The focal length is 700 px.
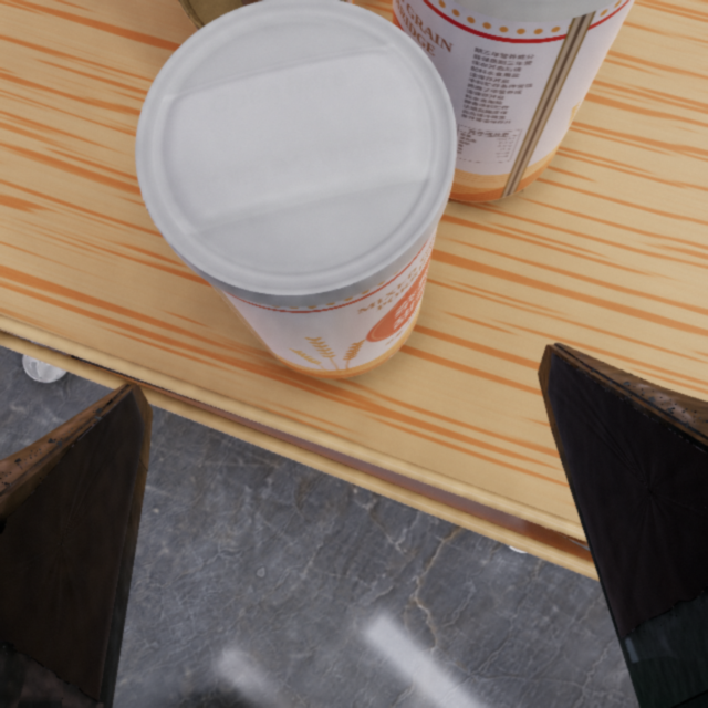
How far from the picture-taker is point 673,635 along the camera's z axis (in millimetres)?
101

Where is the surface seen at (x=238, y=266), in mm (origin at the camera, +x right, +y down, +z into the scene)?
(-23, -17, 137)

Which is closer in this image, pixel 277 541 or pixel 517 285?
pixel 517 285

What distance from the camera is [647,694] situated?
0.113m

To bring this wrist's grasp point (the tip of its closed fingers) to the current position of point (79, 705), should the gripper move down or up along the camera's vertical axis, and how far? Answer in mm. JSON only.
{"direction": "down", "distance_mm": 53}

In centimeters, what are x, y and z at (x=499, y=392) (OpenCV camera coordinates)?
(5.2, 1.4, 25.1)

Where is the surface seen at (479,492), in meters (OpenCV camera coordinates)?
(0.044, 0.048, 0.242)

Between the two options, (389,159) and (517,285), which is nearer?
(389,159)

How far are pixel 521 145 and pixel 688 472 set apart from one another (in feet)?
0.494

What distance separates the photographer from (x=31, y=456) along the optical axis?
103 millimetres

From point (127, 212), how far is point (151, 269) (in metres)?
0.025

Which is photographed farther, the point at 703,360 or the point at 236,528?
the point at 236,528

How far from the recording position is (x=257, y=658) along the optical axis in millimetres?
532

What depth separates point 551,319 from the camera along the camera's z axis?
0.255 m

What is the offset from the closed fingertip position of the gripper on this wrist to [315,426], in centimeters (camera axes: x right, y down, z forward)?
(-1.0, 2.6, 10.9)

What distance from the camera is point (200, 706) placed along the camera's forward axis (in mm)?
529

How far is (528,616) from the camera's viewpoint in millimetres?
524

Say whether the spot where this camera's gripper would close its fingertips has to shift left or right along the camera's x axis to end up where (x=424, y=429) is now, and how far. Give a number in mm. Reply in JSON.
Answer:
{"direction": "right", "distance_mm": 29}

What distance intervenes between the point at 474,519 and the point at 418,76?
0.516ft

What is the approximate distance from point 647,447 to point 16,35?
294 mm

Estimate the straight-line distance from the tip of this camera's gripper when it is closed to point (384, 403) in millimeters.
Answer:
112

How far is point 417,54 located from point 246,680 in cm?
50.5

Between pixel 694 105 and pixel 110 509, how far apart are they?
0.840ft

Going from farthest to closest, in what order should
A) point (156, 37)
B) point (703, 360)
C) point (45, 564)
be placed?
point (156, 37) > point (703, 360) > point (45, 564)

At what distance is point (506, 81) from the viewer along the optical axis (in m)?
0.180

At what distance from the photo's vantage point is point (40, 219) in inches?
10.66

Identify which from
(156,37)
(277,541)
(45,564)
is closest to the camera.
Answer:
(45,564)
